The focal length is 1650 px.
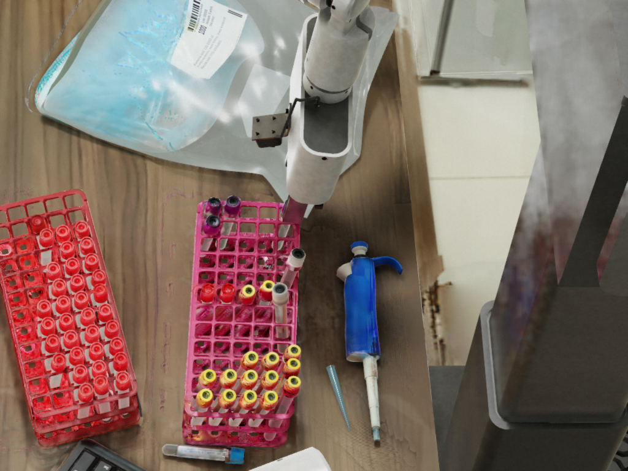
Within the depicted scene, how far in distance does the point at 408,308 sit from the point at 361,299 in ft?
0.188

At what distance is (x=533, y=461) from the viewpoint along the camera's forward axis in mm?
1648

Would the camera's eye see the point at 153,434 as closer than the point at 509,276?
No

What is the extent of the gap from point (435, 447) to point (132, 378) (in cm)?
31.4

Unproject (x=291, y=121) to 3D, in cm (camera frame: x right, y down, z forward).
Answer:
(-2.2, -10.9, 157.3)

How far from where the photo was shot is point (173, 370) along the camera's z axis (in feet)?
5.568

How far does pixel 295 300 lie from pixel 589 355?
1.093 feet

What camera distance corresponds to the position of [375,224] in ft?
5.897

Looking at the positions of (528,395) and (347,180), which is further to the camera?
(347,180)

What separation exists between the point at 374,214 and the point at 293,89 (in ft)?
0.841

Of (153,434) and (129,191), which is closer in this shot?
(153,434)

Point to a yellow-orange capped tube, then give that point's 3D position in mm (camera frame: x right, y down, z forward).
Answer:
[226, 399], at (-83, 156, 1564)

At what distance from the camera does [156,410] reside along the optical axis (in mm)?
1673

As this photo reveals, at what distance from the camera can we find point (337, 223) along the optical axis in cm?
179.6

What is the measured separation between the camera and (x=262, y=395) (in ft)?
5.283

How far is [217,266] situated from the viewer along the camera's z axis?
1682 millimetres

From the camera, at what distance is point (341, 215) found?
1802 mm

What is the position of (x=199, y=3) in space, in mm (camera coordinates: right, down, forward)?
(-130, -262, 1864)
